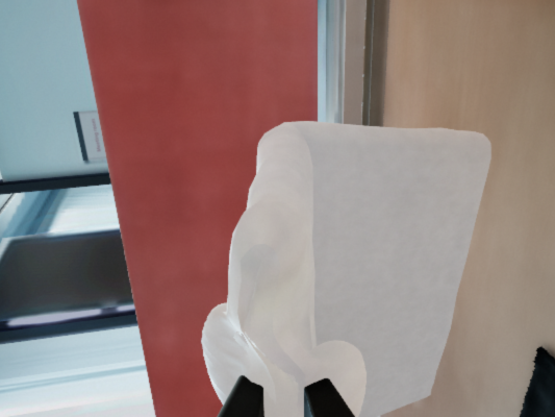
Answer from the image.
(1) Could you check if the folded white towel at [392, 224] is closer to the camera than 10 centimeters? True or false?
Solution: False.
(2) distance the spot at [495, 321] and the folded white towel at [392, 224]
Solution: About 30.6 centimeters.
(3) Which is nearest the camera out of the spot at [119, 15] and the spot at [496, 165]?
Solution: The spot at [496, 165], it seems.
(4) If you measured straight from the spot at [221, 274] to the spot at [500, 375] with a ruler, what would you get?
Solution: Looks like 42.9 centimeters.
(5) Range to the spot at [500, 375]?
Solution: Around 41.3 centimeters.
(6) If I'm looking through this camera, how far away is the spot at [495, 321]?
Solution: Depth: 41.2 centimeters.
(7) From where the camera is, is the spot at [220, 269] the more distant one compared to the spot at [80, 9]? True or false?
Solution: True.
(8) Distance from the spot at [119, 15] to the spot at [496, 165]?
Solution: That's roughly 47.1 centimeters.
